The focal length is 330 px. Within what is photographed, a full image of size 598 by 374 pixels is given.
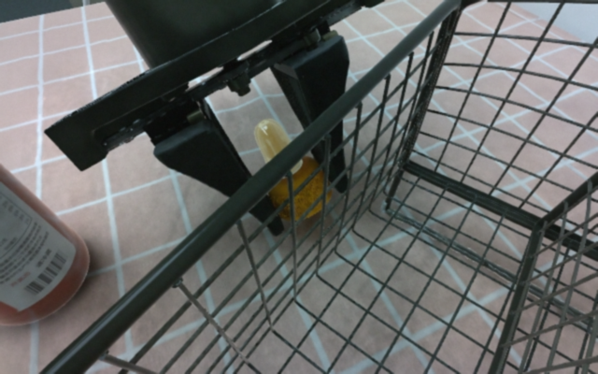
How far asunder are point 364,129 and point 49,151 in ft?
0.710

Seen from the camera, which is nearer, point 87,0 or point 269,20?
point 269,20

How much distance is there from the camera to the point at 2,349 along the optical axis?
15.2 centimetres

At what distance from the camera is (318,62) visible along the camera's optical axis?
0.401 feet

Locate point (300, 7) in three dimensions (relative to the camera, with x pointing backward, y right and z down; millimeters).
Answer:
(-118, 0, -63)

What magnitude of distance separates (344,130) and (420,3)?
0.216 meters

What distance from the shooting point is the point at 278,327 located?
15.7cm

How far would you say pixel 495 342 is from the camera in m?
0.153

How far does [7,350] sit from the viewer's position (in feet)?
0.497

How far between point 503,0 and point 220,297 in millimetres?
161

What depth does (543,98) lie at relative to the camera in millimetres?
259

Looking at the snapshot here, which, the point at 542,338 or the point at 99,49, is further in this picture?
the point at 99,49

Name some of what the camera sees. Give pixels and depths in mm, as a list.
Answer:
- black wire container (108, 332): 44 mm

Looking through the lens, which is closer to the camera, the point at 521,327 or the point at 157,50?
the point at 157,50

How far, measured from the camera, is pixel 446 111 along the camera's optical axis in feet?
0.819

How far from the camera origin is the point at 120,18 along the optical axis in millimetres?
112

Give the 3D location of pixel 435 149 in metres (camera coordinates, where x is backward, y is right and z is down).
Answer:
(-0.226, 0.092, -0.026)

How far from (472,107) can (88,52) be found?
0.329 metres
